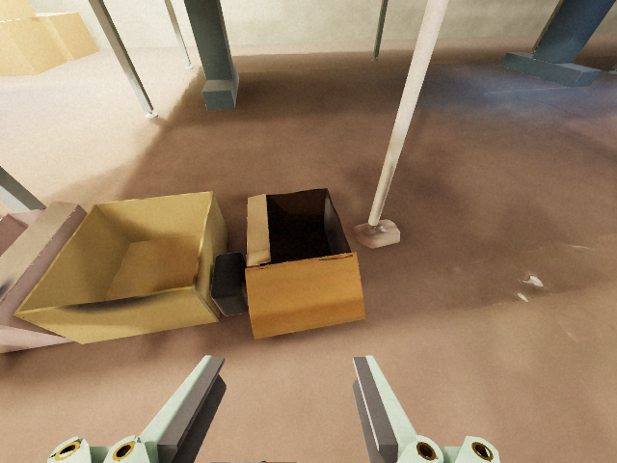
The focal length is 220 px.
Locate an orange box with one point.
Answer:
(306, 241)

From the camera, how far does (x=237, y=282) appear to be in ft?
1.782

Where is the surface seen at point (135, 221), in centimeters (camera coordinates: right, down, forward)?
(-55.5, -3.2, 72.0)

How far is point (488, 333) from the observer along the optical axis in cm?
58.0

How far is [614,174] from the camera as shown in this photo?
1.070 meters

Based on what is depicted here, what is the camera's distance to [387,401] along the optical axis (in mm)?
103

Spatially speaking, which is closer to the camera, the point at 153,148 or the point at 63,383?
the point at 63,383

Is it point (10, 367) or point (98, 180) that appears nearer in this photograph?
point (10, 367)

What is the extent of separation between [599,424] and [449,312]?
31.1 centimetres

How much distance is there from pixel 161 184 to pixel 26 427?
0.838 meters

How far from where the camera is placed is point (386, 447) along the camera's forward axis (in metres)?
0.085

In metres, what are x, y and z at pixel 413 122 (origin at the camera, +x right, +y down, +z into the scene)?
(0.689, -0.714, 1.479)

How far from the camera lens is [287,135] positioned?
1358 millimetres

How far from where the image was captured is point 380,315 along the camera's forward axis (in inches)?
24.05

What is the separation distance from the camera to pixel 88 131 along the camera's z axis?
4.600 ft

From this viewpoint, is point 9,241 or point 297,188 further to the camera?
point 297,188

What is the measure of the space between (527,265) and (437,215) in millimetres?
307
